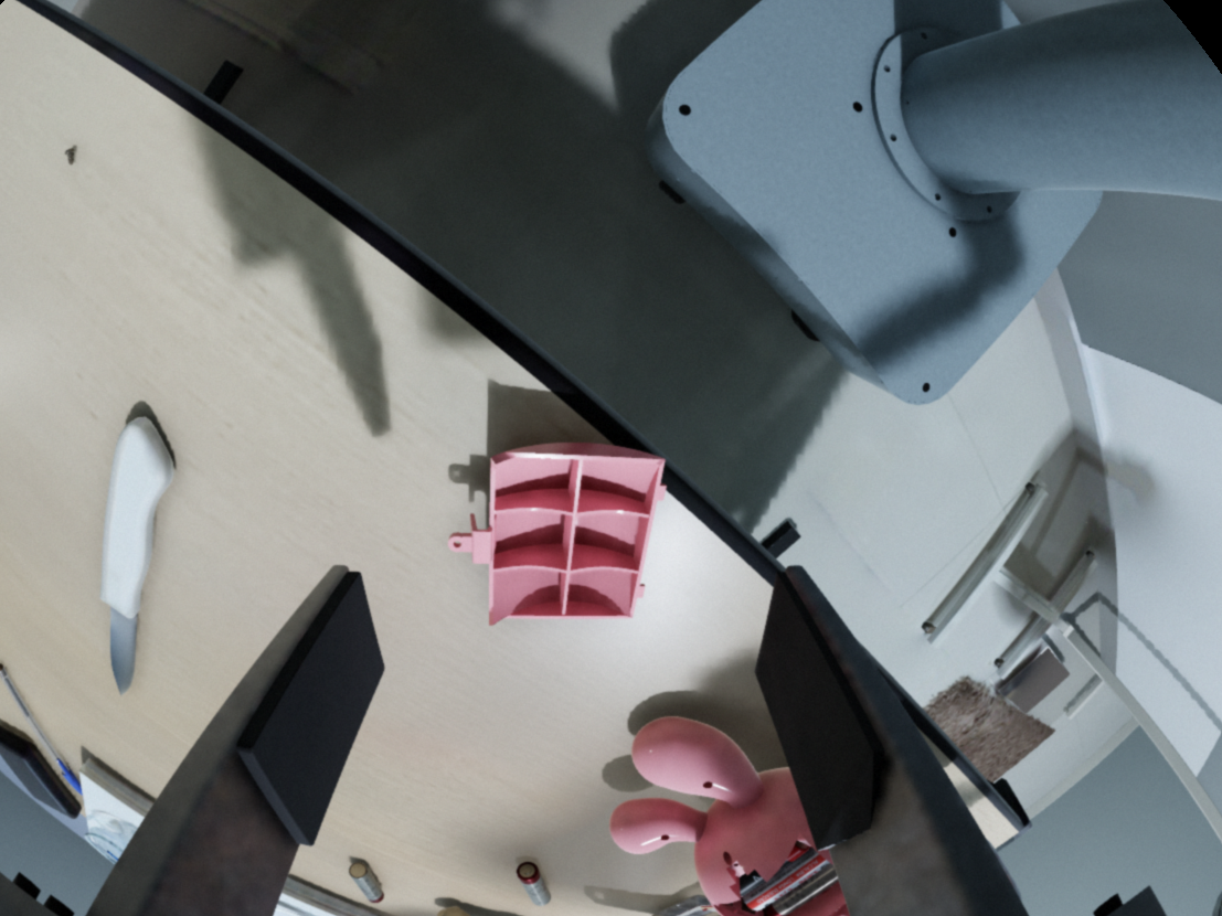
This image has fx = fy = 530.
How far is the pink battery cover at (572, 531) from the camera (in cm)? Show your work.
Real span ≈ 5.9 cm
Edges: (449, 538), (652, 527)
Span in the image = √((652 - 449)² + (538 - 527)²) = 203 px
Distance = focal length · real span / span in the image = 530 · 5.9 / 203 = 15.4 cm
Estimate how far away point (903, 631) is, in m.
1.216
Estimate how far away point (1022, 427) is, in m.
0.950
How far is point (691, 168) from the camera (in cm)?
45.2
